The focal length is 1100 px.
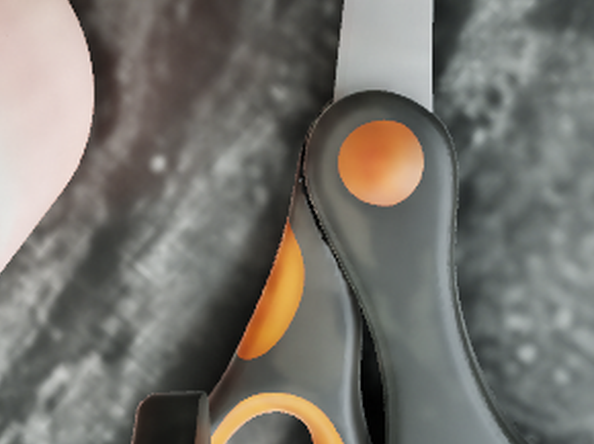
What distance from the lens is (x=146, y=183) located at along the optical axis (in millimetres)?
187

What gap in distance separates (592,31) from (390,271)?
0.049 m

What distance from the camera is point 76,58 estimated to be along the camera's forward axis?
6.67 inches

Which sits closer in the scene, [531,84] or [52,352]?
[531,84]

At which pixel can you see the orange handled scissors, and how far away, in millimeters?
(379, 256), 174 millimeters

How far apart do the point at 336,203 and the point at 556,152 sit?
0.036m

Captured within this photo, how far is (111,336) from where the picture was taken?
19.7cm

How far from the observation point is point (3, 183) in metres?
0.133

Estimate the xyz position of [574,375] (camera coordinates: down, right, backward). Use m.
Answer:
(0.026, 0.047, -0.187)

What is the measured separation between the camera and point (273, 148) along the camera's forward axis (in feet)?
0.595

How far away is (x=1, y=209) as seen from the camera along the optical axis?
0.133m

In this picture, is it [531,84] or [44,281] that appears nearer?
[531,84]

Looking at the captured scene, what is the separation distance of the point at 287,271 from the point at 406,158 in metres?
0.027

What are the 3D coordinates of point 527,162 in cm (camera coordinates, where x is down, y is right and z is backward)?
(-1.0, 3.7, -17.6)

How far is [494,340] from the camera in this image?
187 millimetres

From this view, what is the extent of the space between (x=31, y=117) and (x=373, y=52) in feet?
0.175

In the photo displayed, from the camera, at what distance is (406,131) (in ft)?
0.549
